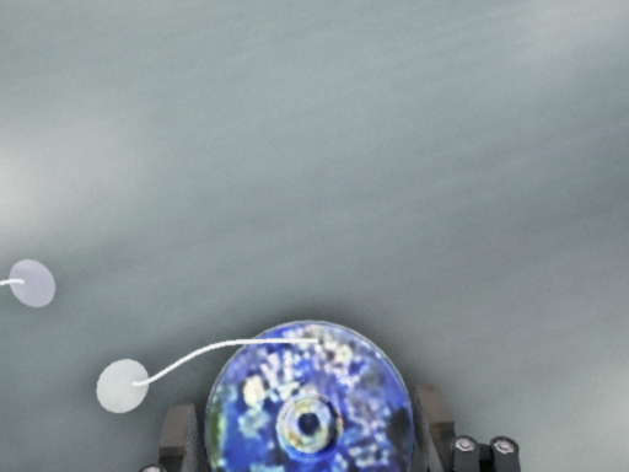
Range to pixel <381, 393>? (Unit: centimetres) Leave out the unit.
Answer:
16.5
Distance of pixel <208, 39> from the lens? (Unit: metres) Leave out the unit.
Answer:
0.223
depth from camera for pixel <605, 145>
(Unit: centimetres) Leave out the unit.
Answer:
21.4
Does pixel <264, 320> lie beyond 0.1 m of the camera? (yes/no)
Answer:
Yes.
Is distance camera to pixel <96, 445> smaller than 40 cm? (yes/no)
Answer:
Yes.
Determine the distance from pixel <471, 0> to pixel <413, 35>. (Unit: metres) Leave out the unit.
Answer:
0.032
